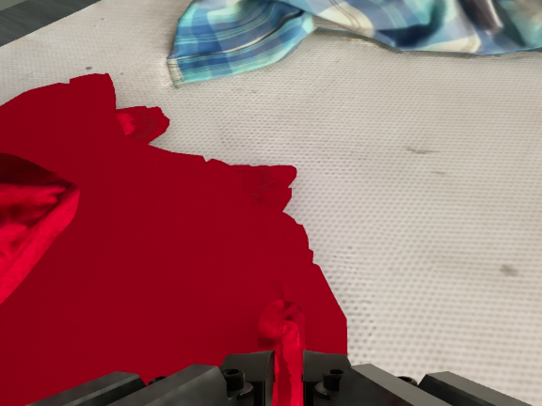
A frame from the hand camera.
Point (x=205, y=267) and point (x=88, y=111): which of them is farther from the lens?
=> Point (x=88, y=111).
i need the depth for point (x=96, y=99)
Answer in meters.
=> Around 0.264 m.
Is the gap between the camera and point (x=11, y=239) smaller than 0.1 m? (Y/N)
=> N.
At what distance from the camera does point (x=234, y=175) appear? Answer in meters.
=> Around 0.205 m.
Next: point (x=88, y=254) or point (x=123, y=108), which is closer to the camera?
=> Point (x=88, y=254).
